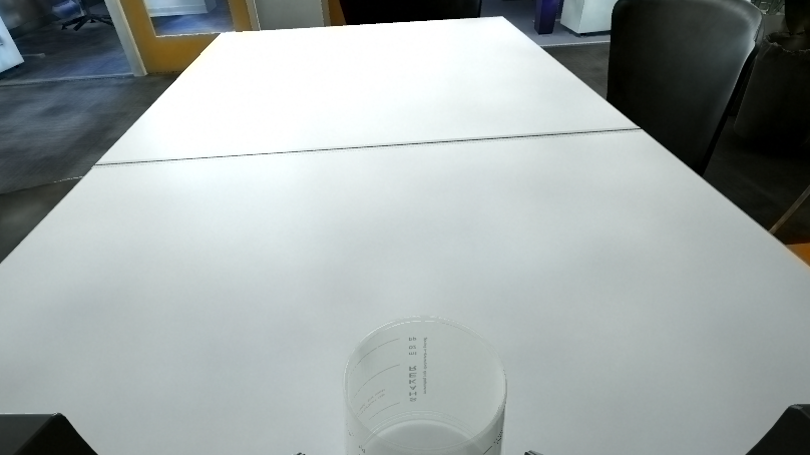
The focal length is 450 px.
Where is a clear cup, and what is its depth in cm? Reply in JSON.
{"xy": [404, 419], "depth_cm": 17.2}
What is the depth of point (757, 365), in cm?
31.9
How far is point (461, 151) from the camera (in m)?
0.597
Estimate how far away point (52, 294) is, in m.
0.407
